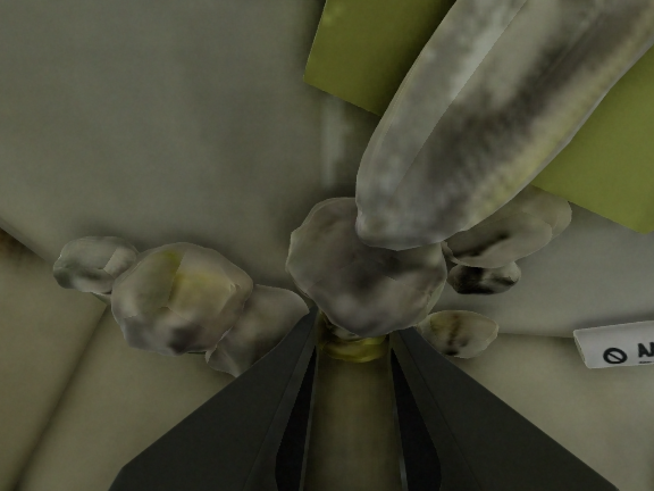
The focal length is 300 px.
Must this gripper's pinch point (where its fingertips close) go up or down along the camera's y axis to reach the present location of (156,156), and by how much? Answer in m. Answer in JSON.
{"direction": "up", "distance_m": 0.047}

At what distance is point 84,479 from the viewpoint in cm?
9.6

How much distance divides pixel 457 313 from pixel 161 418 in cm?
11.1

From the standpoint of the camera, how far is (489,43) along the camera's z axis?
0.02 meters

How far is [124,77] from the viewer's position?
49 mm

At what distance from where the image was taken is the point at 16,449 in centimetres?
9.5

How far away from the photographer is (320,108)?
0.05 metres

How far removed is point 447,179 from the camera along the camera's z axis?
30mm

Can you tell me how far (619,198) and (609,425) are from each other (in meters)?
0.10

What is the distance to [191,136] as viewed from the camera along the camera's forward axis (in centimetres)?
5.7

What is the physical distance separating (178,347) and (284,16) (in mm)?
77

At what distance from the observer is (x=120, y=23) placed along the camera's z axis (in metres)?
0.04

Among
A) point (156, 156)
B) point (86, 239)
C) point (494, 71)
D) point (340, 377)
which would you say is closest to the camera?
point (494, 71)

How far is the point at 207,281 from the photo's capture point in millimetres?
76

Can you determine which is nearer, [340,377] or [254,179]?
[254,179]

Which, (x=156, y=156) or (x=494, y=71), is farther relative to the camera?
(x=156, y=156)

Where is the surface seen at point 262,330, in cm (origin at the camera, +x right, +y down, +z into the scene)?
(-1.9, 2.6, 9.1)

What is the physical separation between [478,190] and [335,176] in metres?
0.04

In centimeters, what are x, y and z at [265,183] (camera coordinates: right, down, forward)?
(-1.3, -1.3, 6.5)

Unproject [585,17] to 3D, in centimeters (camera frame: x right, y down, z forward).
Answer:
(1.8, -1.6, 2.0)

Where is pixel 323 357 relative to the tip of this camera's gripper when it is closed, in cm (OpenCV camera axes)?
(-1.2, 1.6, 0.2)

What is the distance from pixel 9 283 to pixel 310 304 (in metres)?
0.09

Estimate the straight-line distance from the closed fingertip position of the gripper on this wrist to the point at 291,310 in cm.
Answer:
2.9

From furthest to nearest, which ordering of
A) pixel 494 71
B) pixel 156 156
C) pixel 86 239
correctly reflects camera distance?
pixel 86 239
pixel 156 156
pixel 494 71

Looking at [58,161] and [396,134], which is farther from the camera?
[58,161]

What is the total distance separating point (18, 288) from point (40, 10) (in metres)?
0.09

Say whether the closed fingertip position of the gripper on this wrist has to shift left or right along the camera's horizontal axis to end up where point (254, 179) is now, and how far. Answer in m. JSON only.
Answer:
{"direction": "left", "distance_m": 0.026}
